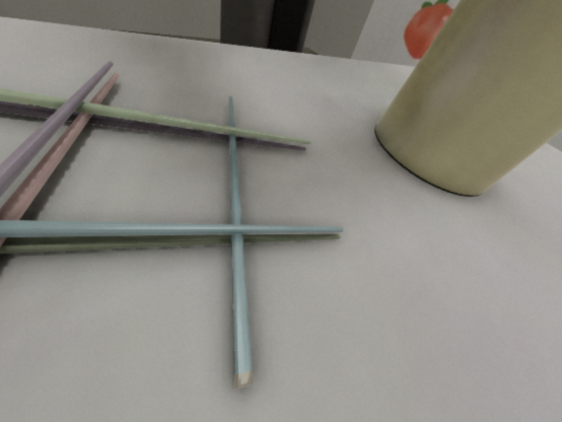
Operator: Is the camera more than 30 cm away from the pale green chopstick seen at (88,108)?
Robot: no
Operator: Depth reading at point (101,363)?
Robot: That's 9.1 cm.
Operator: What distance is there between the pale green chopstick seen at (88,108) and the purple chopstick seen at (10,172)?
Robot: Estimated: 7.5 cm.
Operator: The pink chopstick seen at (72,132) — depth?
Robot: I'd estimate 14.8 cm.
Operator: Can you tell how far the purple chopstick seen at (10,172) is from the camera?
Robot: I'd estimate 10.8 cm.
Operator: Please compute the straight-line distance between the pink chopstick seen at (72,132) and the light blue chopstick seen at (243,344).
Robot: About 16.6 cm apart.
